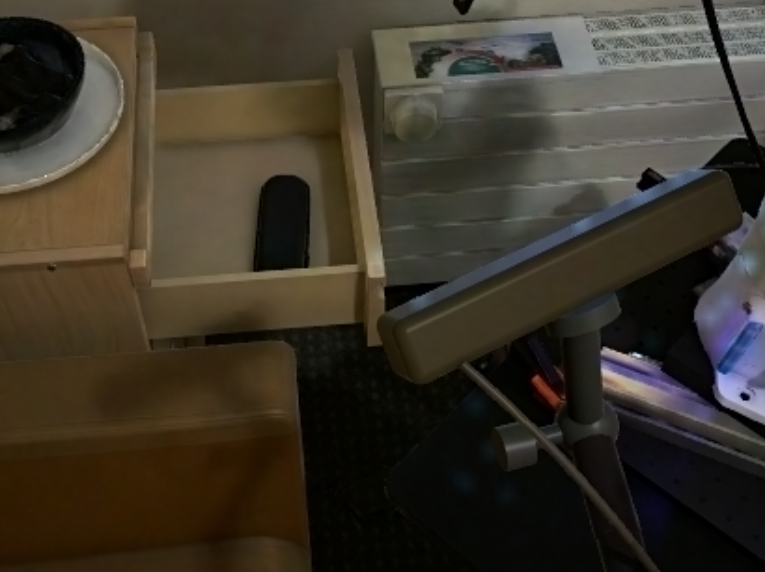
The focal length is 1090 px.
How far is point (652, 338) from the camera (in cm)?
103.7
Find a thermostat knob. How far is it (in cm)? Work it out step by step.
Pixel: (409, 122)
Opposite edges: (413, 95), (413, 143)
Size in pixels = 143 - 95 = 48 px
Actual size: about 6.6 cm
Depth = focal length * actual size / size in pixels = 1090 * 6.6 / 48 = 149.9 cm
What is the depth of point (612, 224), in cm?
47.9
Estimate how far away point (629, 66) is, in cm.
149.4
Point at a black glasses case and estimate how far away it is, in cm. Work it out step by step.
Pixel: (282, 250)
Opposite edges: (257, 223), (309, 223)
Size in pixels = 309 - 257 = 52 px
Actual size: about 6.4 cm
Depth = focal length * actual size / size in pixels = 1090 * 6.4 / 52 = 134.2 cm
